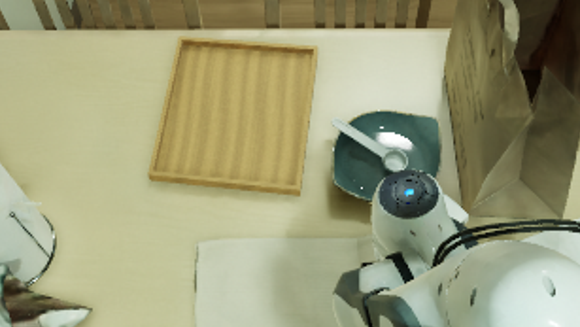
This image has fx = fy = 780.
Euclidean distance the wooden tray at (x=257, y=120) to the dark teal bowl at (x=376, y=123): 0.21m
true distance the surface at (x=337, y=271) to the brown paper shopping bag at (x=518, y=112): 0.40m
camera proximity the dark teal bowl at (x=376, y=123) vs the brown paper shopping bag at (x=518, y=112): The brown paper shopping bag
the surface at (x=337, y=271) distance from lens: 1.29m
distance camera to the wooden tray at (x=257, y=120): 1.42m
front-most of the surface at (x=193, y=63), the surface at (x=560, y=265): The surface at (x=560, y=265)
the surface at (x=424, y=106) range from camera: 1.43m
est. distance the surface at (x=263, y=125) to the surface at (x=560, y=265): 0.88m
